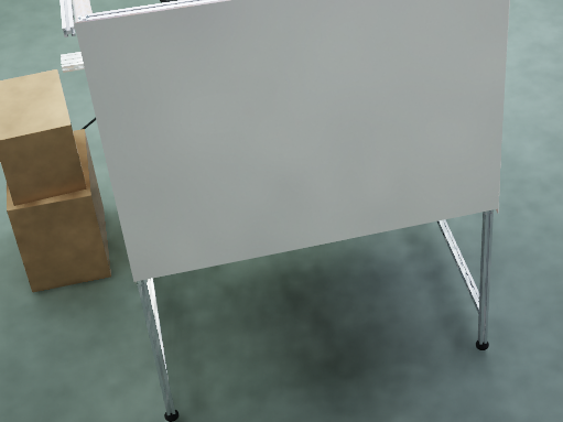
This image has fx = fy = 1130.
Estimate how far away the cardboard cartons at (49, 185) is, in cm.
462.0
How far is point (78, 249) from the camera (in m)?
4.573
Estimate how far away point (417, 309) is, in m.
4.564
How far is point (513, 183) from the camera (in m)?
5.174
